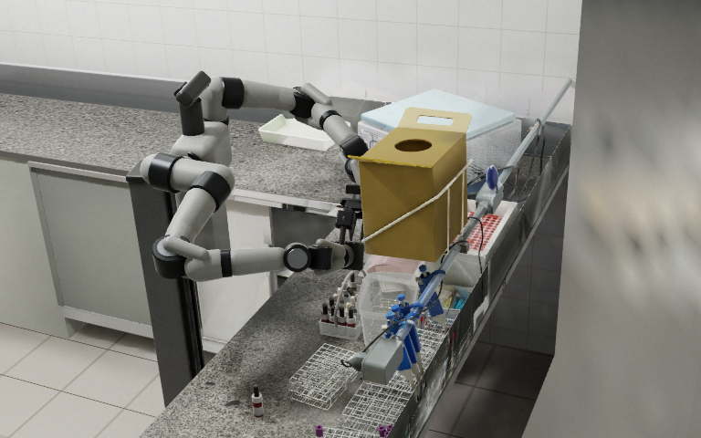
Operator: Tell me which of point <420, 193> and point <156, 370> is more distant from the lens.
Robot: point <156, 370>
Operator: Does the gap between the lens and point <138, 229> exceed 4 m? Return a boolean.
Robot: false
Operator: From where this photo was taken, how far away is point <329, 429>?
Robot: roughly 2.00 m
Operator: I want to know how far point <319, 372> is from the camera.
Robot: roughly 2.26 m
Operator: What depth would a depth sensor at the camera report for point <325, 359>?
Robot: roughly 2.22 m
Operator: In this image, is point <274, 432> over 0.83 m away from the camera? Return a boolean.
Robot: true
